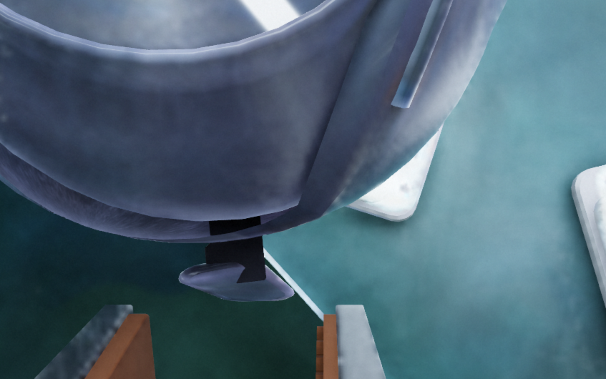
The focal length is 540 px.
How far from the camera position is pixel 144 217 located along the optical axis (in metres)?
0.109

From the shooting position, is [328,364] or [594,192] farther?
[594,192]

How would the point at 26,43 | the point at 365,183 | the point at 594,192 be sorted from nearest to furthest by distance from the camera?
the point at 26,43 < the point at 365,183 < the point at 594,192

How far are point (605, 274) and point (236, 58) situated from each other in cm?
17.6

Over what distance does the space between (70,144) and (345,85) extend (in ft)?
0.119

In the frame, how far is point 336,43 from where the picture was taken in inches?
2.56

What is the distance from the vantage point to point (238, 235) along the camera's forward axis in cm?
8.9

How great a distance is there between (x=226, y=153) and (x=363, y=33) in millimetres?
23

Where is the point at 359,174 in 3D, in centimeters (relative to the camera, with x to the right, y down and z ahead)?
(0.8, -0.2, 7.7)

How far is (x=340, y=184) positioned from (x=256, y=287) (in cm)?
3.7

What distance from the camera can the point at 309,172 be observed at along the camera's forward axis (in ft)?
0.264

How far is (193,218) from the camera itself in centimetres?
9.1

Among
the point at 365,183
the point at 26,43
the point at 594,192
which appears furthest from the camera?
the point at 594,192

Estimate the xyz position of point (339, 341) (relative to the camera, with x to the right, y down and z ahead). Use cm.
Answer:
(0.5, 2.2, 7.7)

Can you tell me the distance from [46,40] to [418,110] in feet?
0.150

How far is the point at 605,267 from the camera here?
18.7 centimetres

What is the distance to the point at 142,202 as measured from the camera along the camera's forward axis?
8.3cm

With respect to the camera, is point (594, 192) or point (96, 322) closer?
point (96, 322)

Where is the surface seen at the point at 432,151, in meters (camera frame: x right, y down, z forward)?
(0.050, -0.014, 0.205)

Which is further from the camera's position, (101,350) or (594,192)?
(594,192)

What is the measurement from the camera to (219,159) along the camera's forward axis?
0.072 meters

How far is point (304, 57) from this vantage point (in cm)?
6.4

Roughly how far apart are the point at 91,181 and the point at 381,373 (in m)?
0.049
